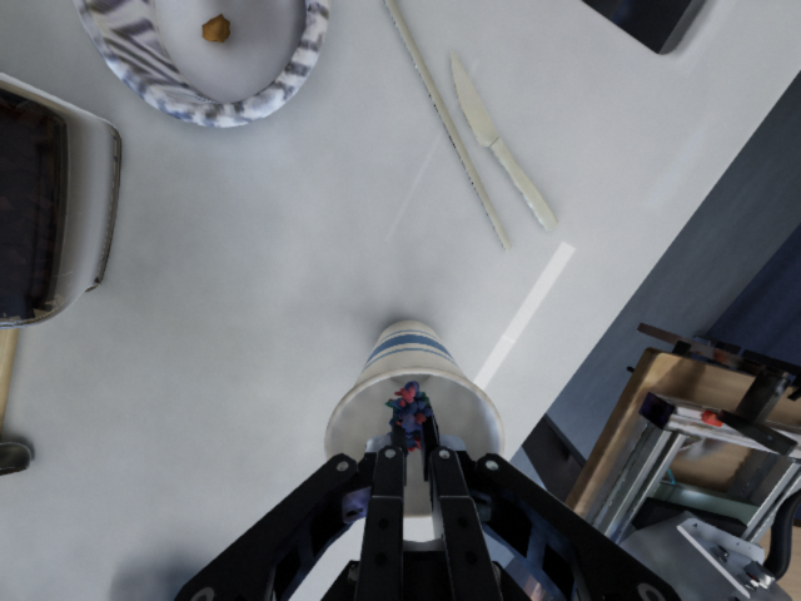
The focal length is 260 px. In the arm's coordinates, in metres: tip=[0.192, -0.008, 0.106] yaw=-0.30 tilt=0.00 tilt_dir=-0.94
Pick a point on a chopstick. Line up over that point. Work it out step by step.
Chopstick: at (391, 8)
Spot straight below the gripper: (408, 356)
Offset right in the picture ≈ -0.013 m
Offset up in the picture ≈ 0.254 m
Picture right, in the arm's axes = (cos(yaw), sin(yaw)) = (cos(-0.30), sin(-0.30)) = (0.955, -0.296)
Picture up, in the arm's axes = (-sin(yaw), cos(yaw)) = (0.296, 0.955)
Move = offset right * picture right + offset up * picture up = -0.013 * (0.955, -0.296) + 0.254 * (0.296, 0.955) = (0.063, 0.246) m
Target = tip + move = (0.192, -0.008) + (0.063, 0.246) = (0.255, 0.238) m
Distance to move = sqrt(0.063^2 + 0.246^2) = 0.254 m
Lined up before the move (within 0.02 m)? 0.254 >= 0.02, so no
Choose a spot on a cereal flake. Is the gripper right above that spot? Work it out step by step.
Cereal flake: at (219, 24)
Spot straight below the gripper: (408, 356)
Offset right in the picture ≈ -0.127 m
Offset up in the picture ≈ 0.241 m
Picture right, in the arm's axes = (cos(yaw), sin(yaw)) = (cos(-0.30), sin(-0.30)) = (0.955, -0.296)
Picture up, in the arm's axes = (-sin(yaw), cos(yaw)) = (0.296, 0.955)
Move = offset right * picture right + offset up * picture up = -0.127 * (0.955, -0.296) + 0.241 * (0.296, 0.955) = (-0.050, 0.268) m
Target = tip + move = (0.192, -0.008) + (-0.050, 0.268) = (0.142, 0.260) m
Distance to move = sqrt((-0.050)^2 + 0.268^2) = 0.273 m
Lined up (within 0.02 m)? 0.273 >= 0.02, so no
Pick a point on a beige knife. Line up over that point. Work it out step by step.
Beige knife: at (497, 147)
Spot straight below the gripper: (408, 356)
Offset right in the picture ≈ 0.066 m
Offset up in the picture ≈ 0.168 m
Picture right, in the arm's axes = (cos(yaw), sin(yaw)) = (cos(-0.30), sin(-0.30)) = (0.955, -0.296)
Picture up, in the arm's axes = (-sin(yaw), cos(yaw)) = (0.296, 0.955)
Move = offset right * picture right + offset up * picture up = 0.066 * (0.955, -0.296) + 0.168 * (0.296, 0.955) = (0.113, 0.141) m
Target = tip + move = (0.192, -0.008) + (0.113, 0.141) = (0.305, 0.133) m
Distance to move = sqrt(0.113^2 + 0.141^2) = 0.181 m
Lined up before the move (within 0.02 m)? 0.181 >= 0.02, so no
